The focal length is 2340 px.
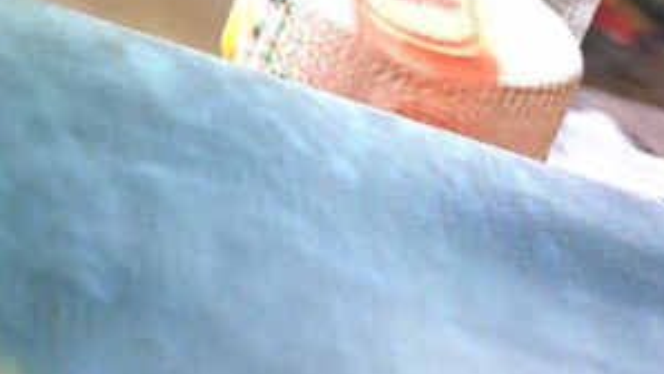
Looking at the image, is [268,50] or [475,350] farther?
[268,50]

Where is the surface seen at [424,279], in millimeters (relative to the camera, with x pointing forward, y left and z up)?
(367, -14, -14)

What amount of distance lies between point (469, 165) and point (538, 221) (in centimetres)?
1.7

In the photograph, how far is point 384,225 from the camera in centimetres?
37.7

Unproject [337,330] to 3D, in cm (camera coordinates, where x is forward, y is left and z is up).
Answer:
(34.3, -0.1, -2.1)

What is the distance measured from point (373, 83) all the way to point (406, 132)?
0.070m

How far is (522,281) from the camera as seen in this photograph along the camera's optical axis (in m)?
0.379

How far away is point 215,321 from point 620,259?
0.310ft

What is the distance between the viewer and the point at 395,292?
35.9 cm

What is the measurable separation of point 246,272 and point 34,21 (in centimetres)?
7.1

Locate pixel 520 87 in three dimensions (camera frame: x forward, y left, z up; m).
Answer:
(0.487, -0.039, 0.021)

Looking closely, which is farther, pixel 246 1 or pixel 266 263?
pixel 246 1

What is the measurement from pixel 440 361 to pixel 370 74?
0.141 m

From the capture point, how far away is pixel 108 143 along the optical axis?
0.366 meters

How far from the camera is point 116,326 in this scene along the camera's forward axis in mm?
322

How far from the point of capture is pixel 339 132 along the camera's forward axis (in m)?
0.400

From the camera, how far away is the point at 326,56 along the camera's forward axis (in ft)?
1.580

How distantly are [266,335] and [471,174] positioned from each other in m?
0.082

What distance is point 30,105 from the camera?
0.367 meters

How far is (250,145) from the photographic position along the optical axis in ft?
1.258
